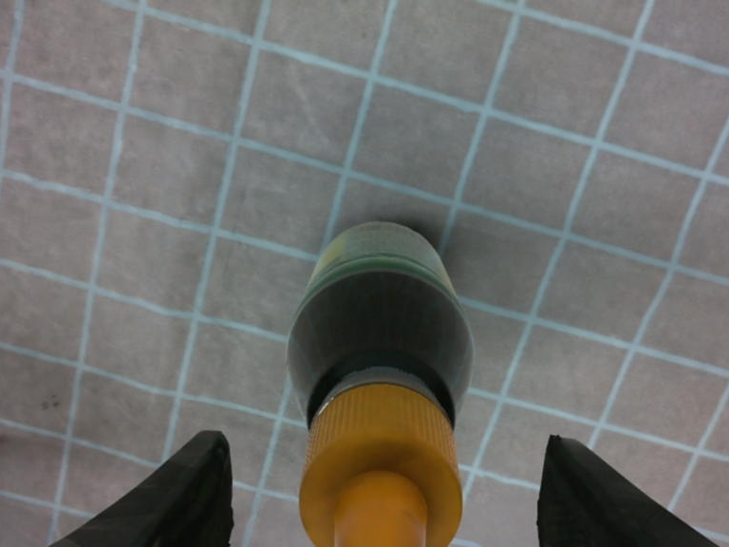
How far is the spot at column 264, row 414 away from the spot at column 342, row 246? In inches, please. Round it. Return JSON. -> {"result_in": 4}
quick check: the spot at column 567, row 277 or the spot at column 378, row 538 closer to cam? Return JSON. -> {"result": "spot at column 378, row 538"}
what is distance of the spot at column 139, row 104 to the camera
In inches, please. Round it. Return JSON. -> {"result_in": 9}
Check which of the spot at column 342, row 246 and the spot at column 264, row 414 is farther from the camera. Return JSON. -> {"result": "spot at column 264, row 414"}
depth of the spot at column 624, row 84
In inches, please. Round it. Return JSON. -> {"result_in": 9}
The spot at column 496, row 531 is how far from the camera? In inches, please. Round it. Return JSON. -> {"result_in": 11}
